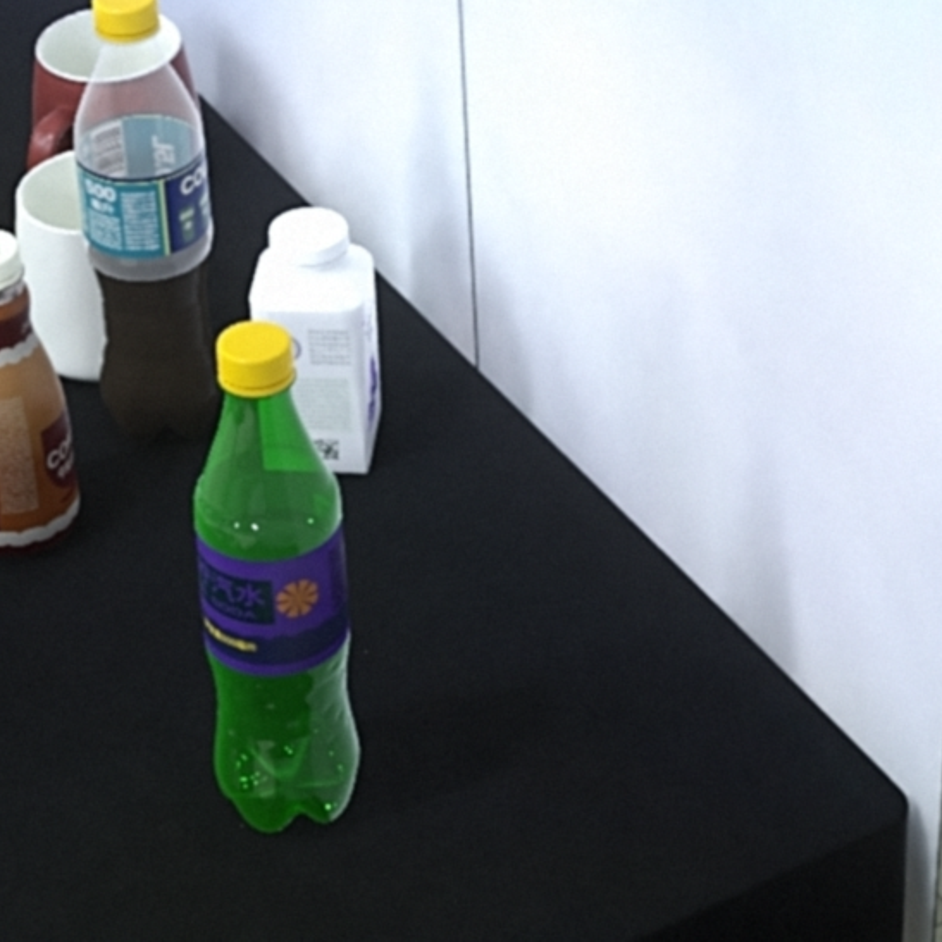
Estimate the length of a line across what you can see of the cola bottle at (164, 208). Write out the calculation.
Actual span ≈ 6.2 cm
Endpoints: (81, 217), (209, 204)
Apparent span = √((209 − 81)² + (217 − 204)²) = 129 px
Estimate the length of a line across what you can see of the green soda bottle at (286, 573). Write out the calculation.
Actual span ≈ 6.1 cm
Endpoints: (199, 581), (345, 569)
Apparent span = √((345 − 199)² + (581 − 569)²) = 146 px
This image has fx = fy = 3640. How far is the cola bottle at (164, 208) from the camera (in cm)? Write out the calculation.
Depth = focal length × actual span / apparent span = 3640 × 6.2 / 129 = 174.9 cm
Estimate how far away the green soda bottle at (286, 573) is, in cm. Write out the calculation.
Depth = focal length × actual span / apparent span = 3640 × 6.1 / 146 = 152.1 cm
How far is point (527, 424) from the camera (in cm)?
182.9
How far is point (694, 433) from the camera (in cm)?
167.9
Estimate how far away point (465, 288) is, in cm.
185.7
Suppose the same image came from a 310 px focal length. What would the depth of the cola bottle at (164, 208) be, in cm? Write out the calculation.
Depth = focal length × actual span / apparent span = 310 × 6.2 / 129 = 14.9 cm
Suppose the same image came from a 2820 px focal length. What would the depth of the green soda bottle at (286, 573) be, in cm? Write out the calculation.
Depth = focal length × actual span / apparent span = 2820 × 6.1 / 146 = 117.8 cm
